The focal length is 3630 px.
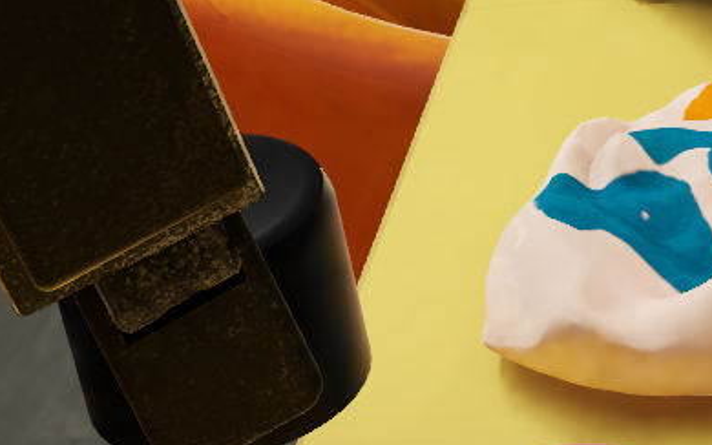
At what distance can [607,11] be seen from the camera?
3.543ft

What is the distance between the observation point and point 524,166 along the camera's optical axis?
3.318 feet

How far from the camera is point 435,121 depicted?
1.045 m

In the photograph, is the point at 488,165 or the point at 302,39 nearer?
the point at 488,165

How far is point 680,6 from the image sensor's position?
107.3 centimetres

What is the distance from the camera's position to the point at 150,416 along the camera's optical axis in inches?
17.27

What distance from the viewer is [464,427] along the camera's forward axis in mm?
906

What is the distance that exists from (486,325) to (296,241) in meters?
0.471

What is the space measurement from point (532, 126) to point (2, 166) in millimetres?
655

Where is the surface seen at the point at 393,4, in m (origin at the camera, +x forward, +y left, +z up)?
(1.742, -0.018, 0.105)

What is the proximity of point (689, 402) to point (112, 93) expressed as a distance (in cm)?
52.9

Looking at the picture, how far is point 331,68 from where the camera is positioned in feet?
4.379

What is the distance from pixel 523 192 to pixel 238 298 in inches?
22.35

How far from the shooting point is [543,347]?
88.4 cm

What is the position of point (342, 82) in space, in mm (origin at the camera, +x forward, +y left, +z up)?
(1334, 5, 51)

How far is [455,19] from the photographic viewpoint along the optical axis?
1.776m

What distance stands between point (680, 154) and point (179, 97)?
56.3 cm

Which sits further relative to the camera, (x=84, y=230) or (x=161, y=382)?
(x=161, y=382)

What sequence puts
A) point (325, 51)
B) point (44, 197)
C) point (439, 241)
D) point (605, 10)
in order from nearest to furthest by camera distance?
1. point (44, 197)
2. point (439, 241)
3. point (605, 10)
4. point (325, 51)

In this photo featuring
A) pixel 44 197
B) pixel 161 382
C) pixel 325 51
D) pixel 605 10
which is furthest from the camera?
pixel 325 51

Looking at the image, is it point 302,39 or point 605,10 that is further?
point 302,39

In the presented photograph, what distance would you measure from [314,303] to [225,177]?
5.4 centimetres

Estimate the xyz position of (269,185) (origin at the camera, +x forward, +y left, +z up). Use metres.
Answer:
(0.453, 0.011, 0.005)
